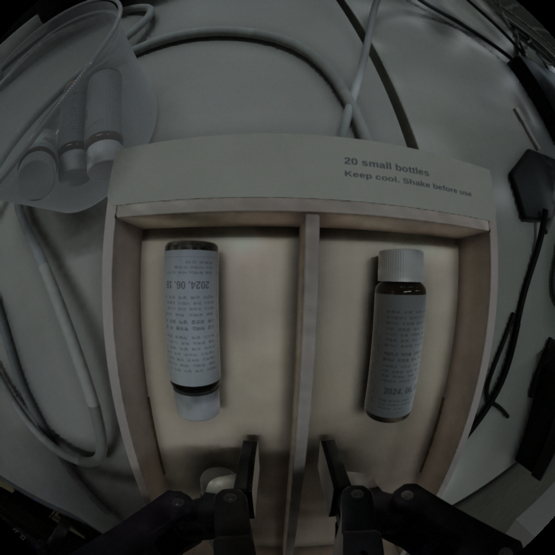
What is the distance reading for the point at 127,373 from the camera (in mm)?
100

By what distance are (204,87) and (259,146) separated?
0.08 metres

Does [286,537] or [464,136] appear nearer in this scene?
[286,537]

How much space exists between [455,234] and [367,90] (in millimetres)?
105

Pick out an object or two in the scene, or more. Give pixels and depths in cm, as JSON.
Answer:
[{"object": "light grey cable", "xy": [4, 328], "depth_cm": 10.8}, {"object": "small bottle", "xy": [186, 348], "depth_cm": 9.2}]

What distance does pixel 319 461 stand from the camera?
107 mm

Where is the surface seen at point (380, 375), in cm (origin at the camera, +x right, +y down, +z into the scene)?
(4.4, 4.2, 9.7)

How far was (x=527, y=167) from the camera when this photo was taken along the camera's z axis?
123mm

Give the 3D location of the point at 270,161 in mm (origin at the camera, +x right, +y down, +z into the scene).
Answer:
(-3, -44, 90)

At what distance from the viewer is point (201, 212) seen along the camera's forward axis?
0.09 metres

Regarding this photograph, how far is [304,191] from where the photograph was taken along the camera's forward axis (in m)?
0.09

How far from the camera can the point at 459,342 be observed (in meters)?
0.11

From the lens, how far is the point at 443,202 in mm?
89

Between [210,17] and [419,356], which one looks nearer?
[419,356]

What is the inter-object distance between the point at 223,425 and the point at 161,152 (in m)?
0.14

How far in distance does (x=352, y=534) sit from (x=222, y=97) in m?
0.20

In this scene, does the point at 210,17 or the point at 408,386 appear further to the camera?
the point at 210,17

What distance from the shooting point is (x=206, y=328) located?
0.315 ft
